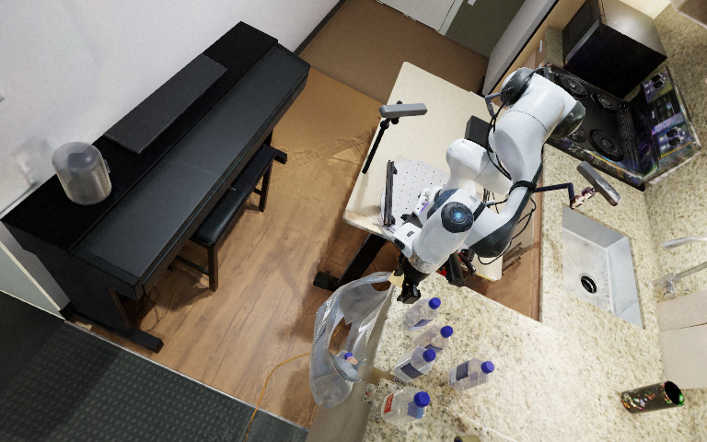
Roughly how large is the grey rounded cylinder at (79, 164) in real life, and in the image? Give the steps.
Real span: about 19.4 cm
Edge pixels: (69, 142), (98, 202)
Span in the image = sqrt((98 - 69)^2 + (202 - 142)^2) = 67 px
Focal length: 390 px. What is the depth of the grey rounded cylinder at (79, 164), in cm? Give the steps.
Distance from the camera = focal length * real span / span in the image = 390 * 19.4 / 67 = 112.9 cm
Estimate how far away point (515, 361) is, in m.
1.290
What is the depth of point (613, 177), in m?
2.105
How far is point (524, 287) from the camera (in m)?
1.681
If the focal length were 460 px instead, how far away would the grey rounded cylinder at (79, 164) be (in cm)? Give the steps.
Distance from the camera = focal length * real span / span in the image = 460 * 19.4 / 67 = 133.2 cm
